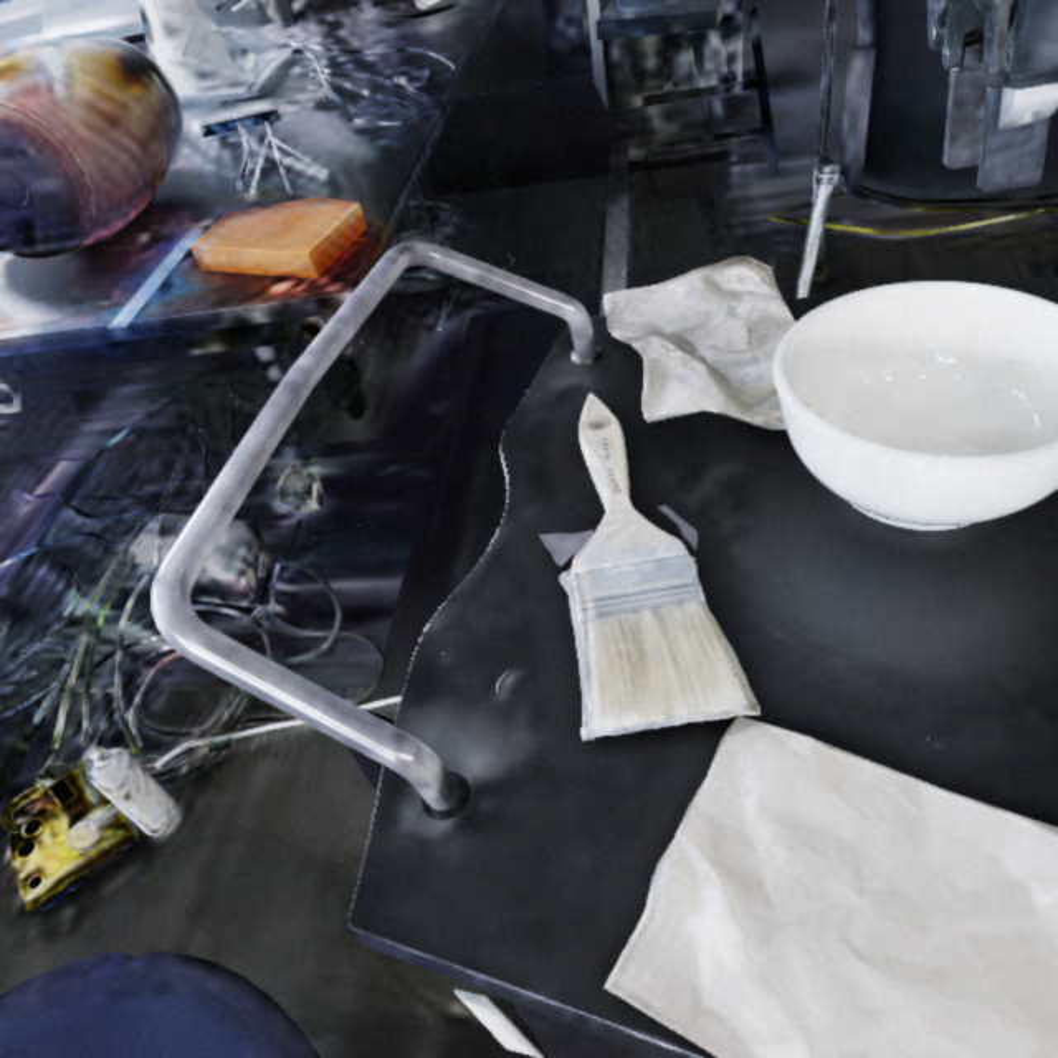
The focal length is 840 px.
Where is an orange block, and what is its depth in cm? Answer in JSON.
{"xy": [271, 243], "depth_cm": 96.8}
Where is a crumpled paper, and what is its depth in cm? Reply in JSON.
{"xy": [705, 309], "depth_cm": 50.2}
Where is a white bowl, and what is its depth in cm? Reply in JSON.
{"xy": [954, 419], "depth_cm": 39.4}
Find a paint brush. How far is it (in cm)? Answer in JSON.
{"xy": [676, 653], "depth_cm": 31.8}
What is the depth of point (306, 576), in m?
1.447
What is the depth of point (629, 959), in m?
0.252
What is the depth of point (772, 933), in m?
0.250
